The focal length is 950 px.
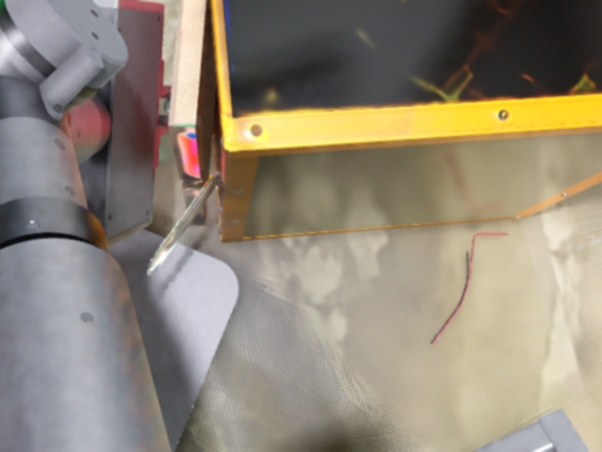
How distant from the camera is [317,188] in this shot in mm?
680

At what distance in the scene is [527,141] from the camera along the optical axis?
22.97 inches

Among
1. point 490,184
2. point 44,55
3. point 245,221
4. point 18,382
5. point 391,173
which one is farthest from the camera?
point 245,221

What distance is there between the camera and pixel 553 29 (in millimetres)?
552

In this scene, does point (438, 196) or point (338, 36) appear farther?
point (438, 196)

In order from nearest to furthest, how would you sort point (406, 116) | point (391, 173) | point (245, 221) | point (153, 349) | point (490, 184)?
point (406, 116) < point (391, 173) < point (490, 184) < point (245, 221) < point (153, 349)

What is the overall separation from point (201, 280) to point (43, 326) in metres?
0.611

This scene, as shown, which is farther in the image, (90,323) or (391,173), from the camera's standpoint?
(391,173)

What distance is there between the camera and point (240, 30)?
53.5cm

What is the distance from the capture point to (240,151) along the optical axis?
525mm

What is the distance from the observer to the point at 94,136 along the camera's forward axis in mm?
539

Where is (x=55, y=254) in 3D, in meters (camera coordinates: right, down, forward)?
(-0.080, 0.009, 0.311)

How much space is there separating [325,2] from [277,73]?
2.00 inches

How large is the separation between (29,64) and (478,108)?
26.0 centimetres

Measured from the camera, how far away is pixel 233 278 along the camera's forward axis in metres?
0.900

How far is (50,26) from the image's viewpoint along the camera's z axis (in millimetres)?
385

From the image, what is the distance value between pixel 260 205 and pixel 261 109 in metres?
0.208

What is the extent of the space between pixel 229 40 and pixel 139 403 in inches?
11.72

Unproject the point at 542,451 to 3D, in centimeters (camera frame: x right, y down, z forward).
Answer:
(5.9, 5.5, 23.2)

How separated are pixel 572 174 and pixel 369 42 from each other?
0.254 m

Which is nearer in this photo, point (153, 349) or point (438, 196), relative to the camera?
point (438, 196)

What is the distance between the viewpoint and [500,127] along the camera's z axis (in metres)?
0.540

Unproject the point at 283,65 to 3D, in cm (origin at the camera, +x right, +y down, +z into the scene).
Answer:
(-1.0, -9.1, 53.4)
